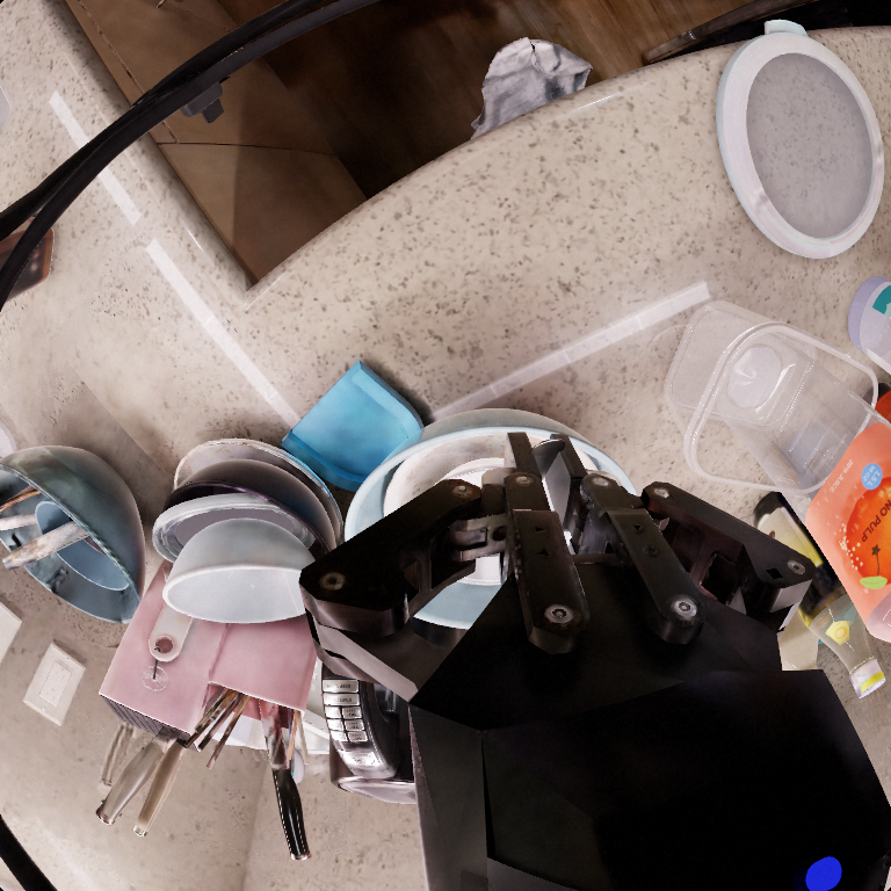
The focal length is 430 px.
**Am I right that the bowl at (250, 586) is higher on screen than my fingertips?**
No

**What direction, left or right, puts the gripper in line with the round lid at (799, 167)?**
Right

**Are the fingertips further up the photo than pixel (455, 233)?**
No

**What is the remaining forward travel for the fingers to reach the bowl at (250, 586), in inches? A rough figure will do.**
5 inches

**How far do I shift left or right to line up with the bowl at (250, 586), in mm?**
Left: 235 millimetres

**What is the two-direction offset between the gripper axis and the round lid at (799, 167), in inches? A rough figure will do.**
Right: 9 inches; up: 7 inches

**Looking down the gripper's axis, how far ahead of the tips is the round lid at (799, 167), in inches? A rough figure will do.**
5 inches

